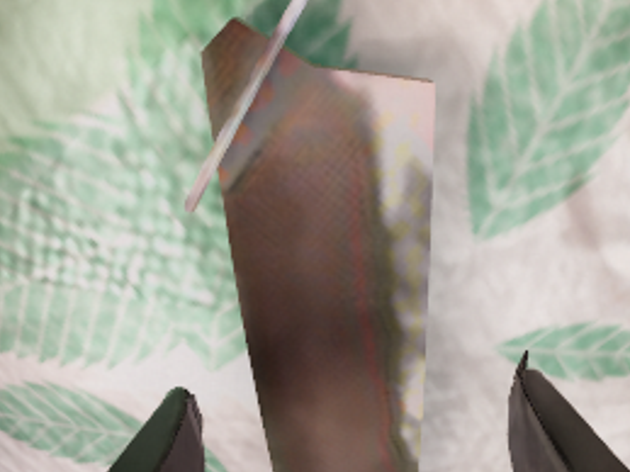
Along the camera's viewing axis, the short flat metal bar near column 317, row 210 is 9.8 cm out.
Along the camera's viewing axis, the surface at column 327, row 86 is 9.0 cm out.
The depth of the surface at column 249, row 59 is 8.9 cm.
The depth at the surface at column 212, row 208 is 10.6 cm.
Seen from the camera, the surface at column 370, row 436 lies at a depth of 11.6 cm.
